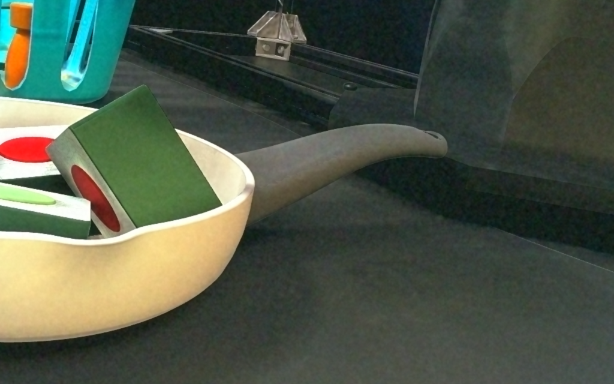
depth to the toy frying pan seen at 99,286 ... 123 millimetres
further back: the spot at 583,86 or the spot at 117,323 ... the spot at 583,86
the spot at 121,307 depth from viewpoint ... 129 millimetres
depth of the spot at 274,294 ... 178 millimetres
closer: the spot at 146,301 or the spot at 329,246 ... the spot at 146,301
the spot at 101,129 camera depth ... 142 millimetres
